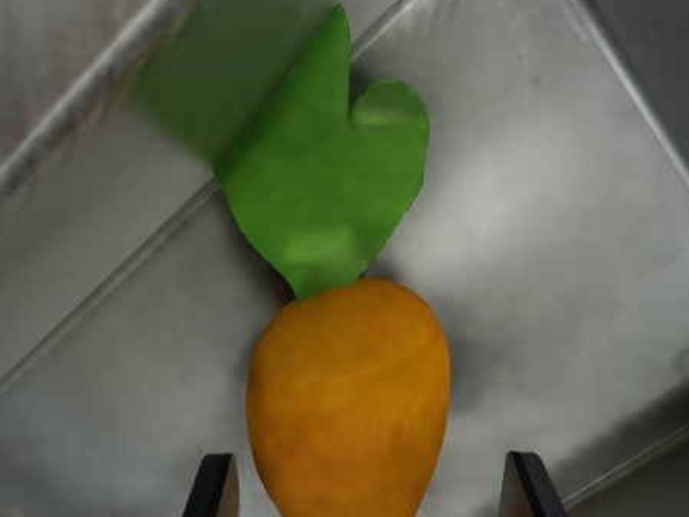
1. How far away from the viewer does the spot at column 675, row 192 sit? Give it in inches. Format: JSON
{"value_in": 4.6}
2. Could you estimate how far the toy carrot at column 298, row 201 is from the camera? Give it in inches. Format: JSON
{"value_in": 4.2}
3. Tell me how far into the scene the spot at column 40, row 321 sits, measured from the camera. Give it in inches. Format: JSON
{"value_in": 4.2}
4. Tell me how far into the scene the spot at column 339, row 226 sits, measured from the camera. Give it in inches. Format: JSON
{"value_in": 4.3}
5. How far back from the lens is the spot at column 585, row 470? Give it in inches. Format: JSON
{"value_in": 5.7}
